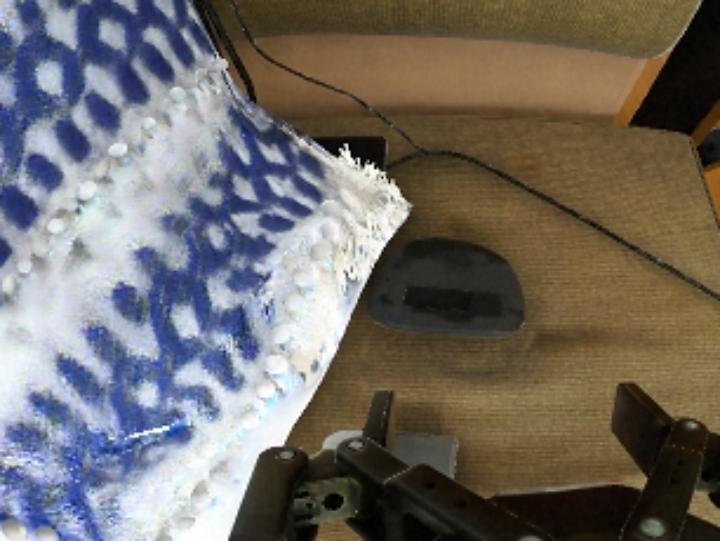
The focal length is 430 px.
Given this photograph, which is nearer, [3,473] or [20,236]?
[3,473]

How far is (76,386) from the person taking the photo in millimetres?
157

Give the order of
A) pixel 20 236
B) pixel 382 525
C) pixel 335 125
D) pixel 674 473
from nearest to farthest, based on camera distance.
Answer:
pixel 674 473, pixel 382 525, pixel 20 236, pixel 335 125

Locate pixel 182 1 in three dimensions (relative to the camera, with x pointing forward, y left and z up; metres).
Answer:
(0.216, 0.112, 0.166)

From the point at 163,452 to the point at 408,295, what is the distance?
18.0cm

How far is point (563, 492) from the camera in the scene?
0.083 m

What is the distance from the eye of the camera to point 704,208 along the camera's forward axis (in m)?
0.306

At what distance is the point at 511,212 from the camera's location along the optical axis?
33.2 centimetres

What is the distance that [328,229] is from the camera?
0.850 ft

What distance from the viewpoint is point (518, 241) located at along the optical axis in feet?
1.050

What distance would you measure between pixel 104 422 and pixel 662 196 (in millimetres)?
438

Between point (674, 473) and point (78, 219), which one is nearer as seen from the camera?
point (674, 473)

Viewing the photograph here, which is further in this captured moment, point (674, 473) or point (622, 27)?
point (622, 27)

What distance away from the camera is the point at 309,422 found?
293 millimetres

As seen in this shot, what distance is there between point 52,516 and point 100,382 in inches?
2.81

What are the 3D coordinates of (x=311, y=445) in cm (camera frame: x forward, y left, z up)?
(28.7, 3.6, -12.3)

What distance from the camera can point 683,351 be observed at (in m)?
0.258

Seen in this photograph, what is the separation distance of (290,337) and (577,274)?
8.47 inches

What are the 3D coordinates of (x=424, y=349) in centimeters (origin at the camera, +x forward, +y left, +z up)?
(30.2, -4.6, -5.6)

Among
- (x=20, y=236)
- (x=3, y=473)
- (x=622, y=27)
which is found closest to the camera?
(x=3, y=473)

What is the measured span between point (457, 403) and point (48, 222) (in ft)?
0.891

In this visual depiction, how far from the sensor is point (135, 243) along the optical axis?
0.606 feet

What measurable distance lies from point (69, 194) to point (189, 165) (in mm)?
66
